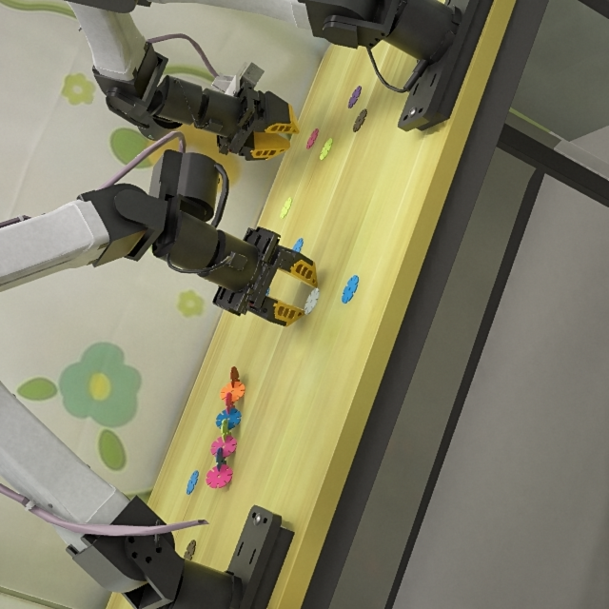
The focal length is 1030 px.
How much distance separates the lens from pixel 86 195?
104.4cm

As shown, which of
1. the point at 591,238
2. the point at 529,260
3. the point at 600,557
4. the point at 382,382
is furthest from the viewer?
the point at 529,260

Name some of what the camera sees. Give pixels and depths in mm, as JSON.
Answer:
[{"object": "pink snowflake block", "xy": [217, 481], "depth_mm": 1203}]

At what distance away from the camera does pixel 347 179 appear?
4.178 feet

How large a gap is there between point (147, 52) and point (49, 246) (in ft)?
1.430

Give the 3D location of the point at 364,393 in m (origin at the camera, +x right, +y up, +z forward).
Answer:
(0.058, -0.085, 0.983)

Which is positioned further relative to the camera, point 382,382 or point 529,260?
point 529,260

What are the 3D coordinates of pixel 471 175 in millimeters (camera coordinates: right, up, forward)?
(171, 132, 1054)

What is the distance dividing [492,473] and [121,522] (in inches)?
52.50

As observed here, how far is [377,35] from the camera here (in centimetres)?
104.5

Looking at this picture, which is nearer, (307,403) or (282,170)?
(307,403)

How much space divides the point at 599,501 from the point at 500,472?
340 millimetres

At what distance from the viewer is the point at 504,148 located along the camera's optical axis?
5.294ft

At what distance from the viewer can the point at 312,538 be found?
3.129 ft

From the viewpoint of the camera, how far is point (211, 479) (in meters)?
1.208

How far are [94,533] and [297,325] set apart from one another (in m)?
0.400

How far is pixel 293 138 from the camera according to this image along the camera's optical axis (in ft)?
5.289

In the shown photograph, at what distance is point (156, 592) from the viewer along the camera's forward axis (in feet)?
3.097
